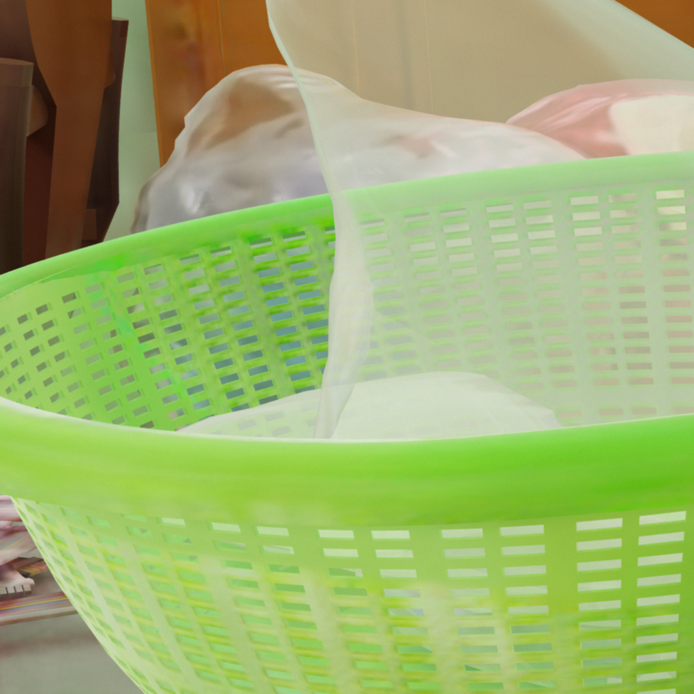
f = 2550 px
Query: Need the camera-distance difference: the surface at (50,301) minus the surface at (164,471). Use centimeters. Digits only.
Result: 18.4
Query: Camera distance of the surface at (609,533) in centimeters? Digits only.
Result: 40.7
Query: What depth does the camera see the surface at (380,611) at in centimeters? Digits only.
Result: 42.7
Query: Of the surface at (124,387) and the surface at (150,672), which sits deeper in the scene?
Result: surface at (124,387)
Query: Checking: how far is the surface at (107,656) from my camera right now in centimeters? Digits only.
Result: 62.1
